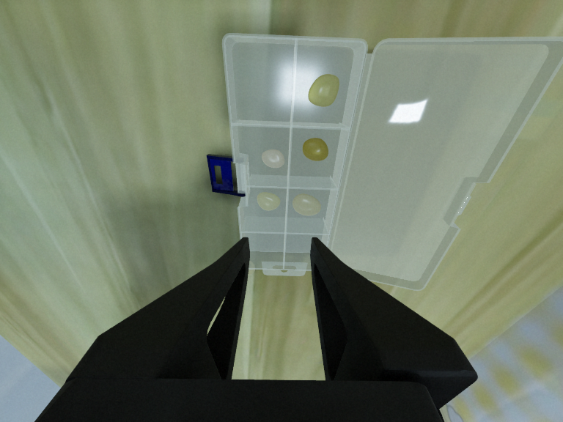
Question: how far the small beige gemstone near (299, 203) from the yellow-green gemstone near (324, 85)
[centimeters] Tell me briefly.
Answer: 6.9 cm

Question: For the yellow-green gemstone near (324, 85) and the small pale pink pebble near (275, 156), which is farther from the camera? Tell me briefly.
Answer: The small pale pink pebble, by depth.

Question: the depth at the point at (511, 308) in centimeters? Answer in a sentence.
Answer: It's 21.3 cm away.

